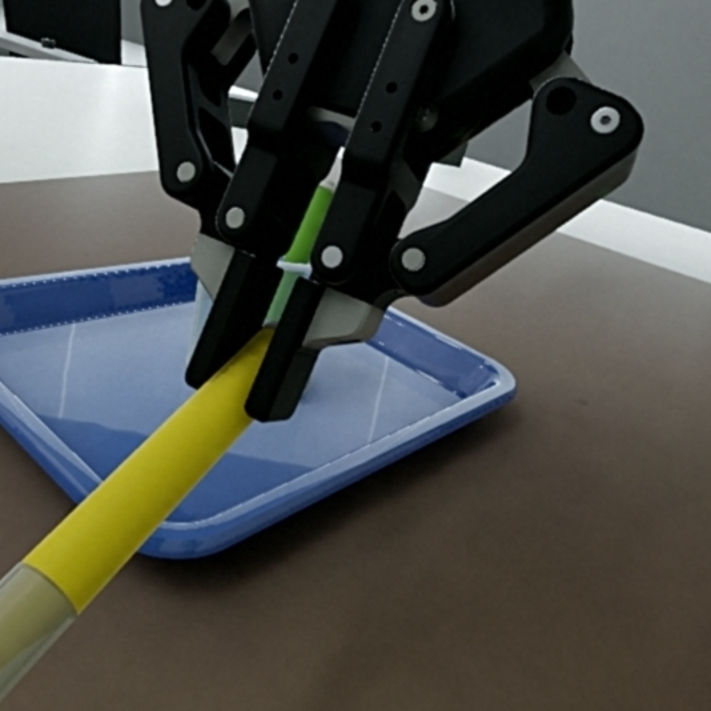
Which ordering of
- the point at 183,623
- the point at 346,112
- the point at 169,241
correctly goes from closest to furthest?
the point at 346,112 < the point at 183,623 < the point at 169,241

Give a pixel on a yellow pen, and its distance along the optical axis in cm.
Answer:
(111, 519), 14.0 cm

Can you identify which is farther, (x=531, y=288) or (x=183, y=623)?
(x=531, y=288)

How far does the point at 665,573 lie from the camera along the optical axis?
38.5cm

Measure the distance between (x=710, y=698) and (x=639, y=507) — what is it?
0.140 meters

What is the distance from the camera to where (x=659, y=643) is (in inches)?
13.15

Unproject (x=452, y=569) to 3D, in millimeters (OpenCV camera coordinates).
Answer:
(45, 105, 341)

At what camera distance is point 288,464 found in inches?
14.80

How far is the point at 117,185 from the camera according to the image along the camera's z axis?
0.782 meters

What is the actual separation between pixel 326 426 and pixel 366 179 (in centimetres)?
27.4

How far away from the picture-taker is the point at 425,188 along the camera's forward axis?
1190 mm

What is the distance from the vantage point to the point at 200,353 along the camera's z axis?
175mm

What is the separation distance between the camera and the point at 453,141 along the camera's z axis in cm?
17.2

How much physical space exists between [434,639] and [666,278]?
83.7 centimetres

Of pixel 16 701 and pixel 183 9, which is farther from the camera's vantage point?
pixel 16 701

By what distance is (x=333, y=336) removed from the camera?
0.169m

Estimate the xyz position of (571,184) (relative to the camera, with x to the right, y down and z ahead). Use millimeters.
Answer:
(44, -35, 151)

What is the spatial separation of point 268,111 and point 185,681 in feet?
0.651
